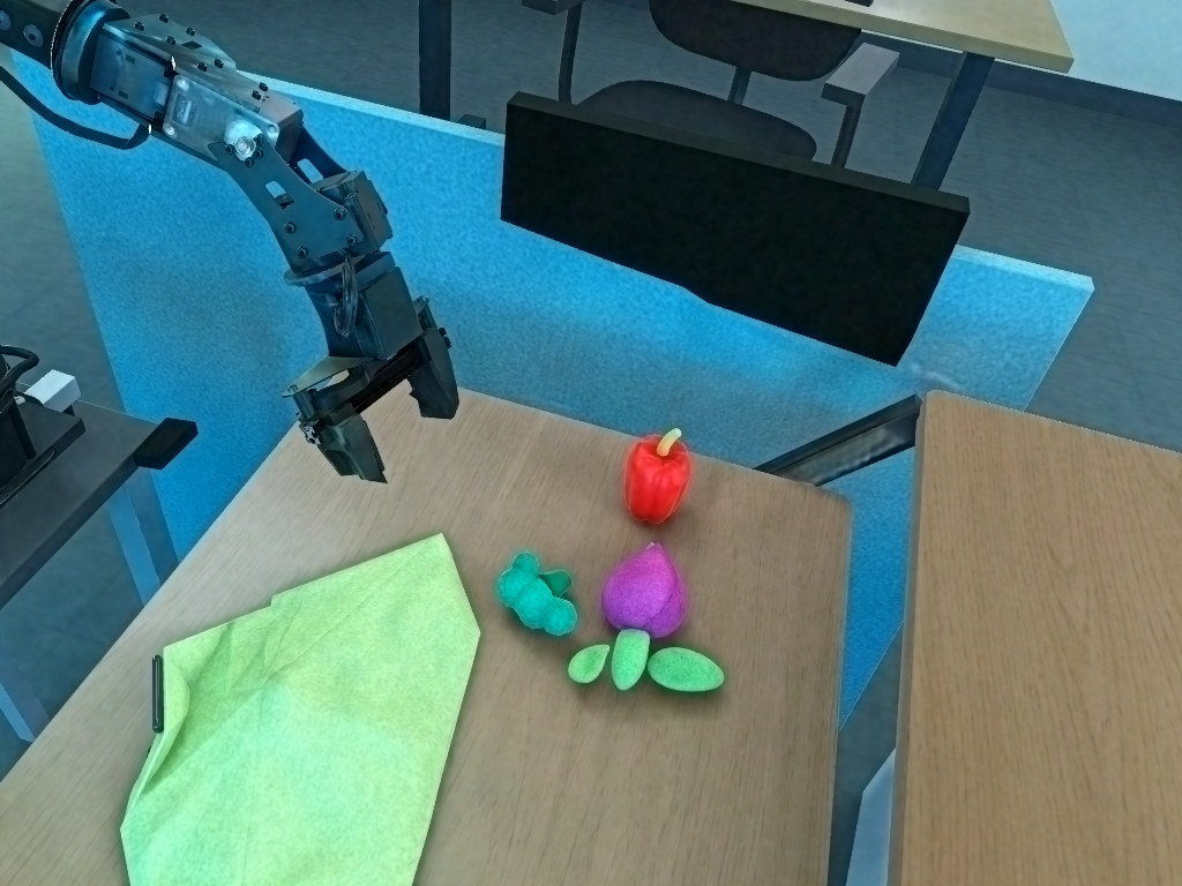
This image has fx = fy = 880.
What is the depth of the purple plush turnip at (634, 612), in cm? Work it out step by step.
True size ≈ 4.9 cm
Edges: (603, 589), (665, 635)
Apparent size = √((665 − 603)² + (635 − 589)²) = 77 px
Depth = focal length × true size ÷ apparent size = 880 × 4.9 ÷ 77 = 56.0 cm
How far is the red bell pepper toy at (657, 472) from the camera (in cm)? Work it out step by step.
True size ≈ 6.5 cm
Edges: (657, 435), (657, 523)
Apparent size = 523 − 435 = 88 px
Depth = focal length × true size ÷ apparent size = 880 × 6.5 ÷ 88 = 65.0 cm
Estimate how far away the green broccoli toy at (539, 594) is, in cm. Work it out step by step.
True size ≈ 5.3 cm
Edges: (501, 575), (575, 613)
Apparent size = √((575 − 501)² + (613 − 575)²) = 83 px
Depth = focal length × true size ÷ apparent size = 880 × 5.3 ÷ 83 = 56.2 cm
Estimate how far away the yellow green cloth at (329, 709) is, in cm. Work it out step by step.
True size ≈ 16.5 cm
Edges: (152, 709), (460, 709)
Apparent size = 460 − 152 = 308 px
Depth = focal length × true size ÷ apparent size = 880 × 16.5 ÷ 308 = 47.1 cm
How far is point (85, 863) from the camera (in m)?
0.441
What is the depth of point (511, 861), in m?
0.467
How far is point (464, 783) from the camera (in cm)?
49.4
